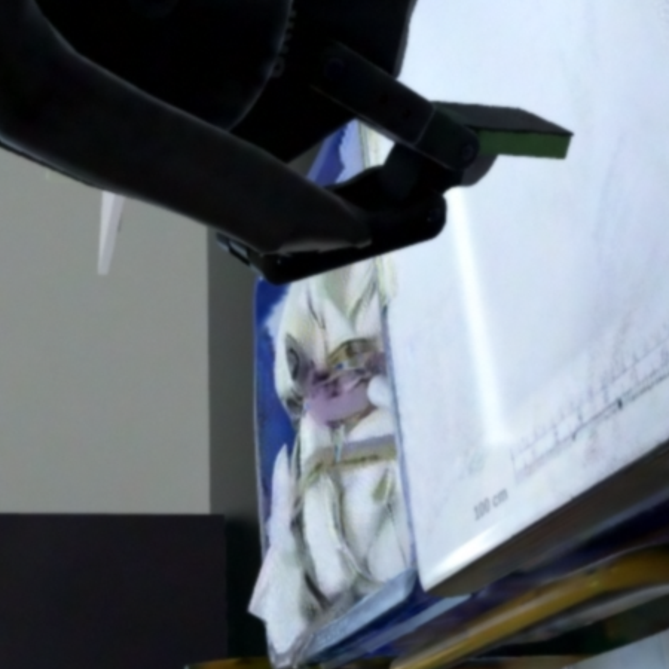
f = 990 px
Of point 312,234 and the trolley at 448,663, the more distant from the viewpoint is the trolley at 448,663.
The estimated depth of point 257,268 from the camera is 9.7 inches.
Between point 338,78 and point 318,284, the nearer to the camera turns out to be point 338,78.
